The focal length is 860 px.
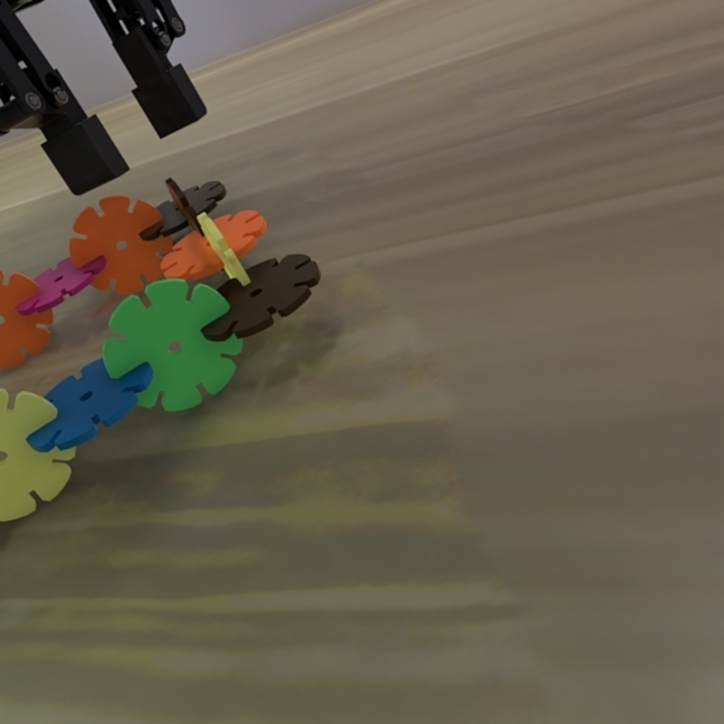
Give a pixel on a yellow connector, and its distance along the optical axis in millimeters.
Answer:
(218, 240), 211 millimeters

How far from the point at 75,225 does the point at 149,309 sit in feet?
0.293

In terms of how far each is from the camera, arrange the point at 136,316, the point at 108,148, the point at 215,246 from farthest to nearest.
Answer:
1. the point at 108,148
2. the point at 215,246
3. the point at 136,316

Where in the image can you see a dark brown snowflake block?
[264,301]

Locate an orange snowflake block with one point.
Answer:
[118,266]

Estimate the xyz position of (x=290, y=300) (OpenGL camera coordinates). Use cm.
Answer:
(-1.6, 1.4, -19.6)

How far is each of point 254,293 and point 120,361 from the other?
35mm

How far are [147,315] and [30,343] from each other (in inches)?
3.93

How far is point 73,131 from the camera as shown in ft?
0.804

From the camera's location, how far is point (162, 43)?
0.919 ft

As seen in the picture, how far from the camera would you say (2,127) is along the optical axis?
236mm

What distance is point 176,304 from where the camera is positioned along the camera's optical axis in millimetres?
199

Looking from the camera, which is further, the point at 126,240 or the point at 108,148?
the point at 126,240

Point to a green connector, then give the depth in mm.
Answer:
[172, 324], 200 mm

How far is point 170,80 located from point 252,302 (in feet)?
0.379

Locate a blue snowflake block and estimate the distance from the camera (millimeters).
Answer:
(76, 421), 191 millimeters

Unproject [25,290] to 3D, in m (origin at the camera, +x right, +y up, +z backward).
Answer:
(-0.106, 0.022, -0.272)

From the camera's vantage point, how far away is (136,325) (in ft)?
0.646

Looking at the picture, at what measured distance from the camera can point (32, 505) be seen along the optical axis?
20.2 cm

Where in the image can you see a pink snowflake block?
[79,277]

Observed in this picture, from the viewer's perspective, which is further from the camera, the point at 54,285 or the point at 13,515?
the point at 54,285

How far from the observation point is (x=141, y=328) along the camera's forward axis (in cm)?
19.8

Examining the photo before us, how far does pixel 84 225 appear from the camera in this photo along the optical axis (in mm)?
272
